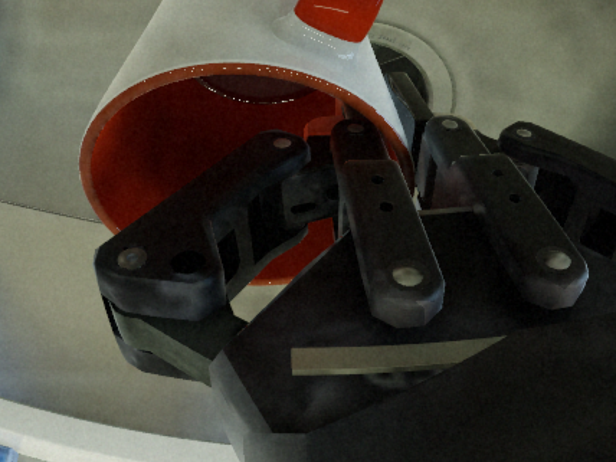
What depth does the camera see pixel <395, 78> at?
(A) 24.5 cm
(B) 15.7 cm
(B)
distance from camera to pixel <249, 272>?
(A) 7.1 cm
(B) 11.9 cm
(B)
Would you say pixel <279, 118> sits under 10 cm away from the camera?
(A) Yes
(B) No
(B)
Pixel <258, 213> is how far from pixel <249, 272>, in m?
0.021 m.
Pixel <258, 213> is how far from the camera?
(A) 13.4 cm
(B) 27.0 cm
(A)
